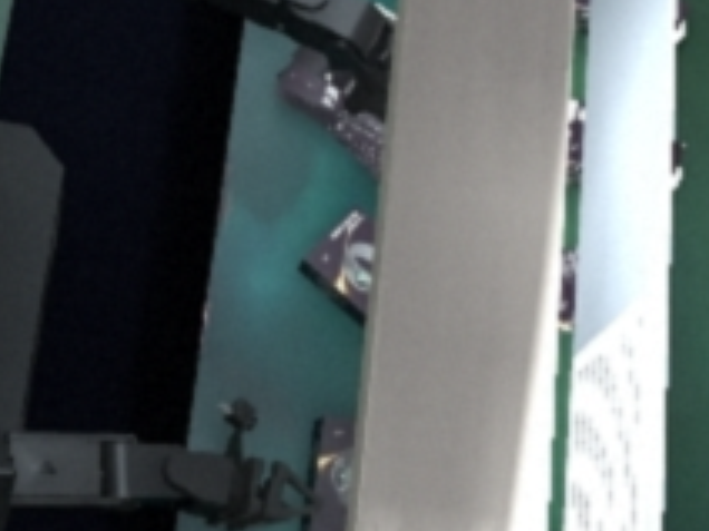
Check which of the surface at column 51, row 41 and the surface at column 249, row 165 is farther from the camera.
the surface at column 51, row 41

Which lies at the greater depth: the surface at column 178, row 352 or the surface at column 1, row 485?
the surface at column 178, row 352

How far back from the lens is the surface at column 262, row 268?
6.5 feet

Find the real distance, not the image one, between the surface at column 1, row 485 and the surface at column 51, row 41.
4.7 feet

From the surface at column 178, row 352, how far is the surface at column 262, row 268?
2.5 feet

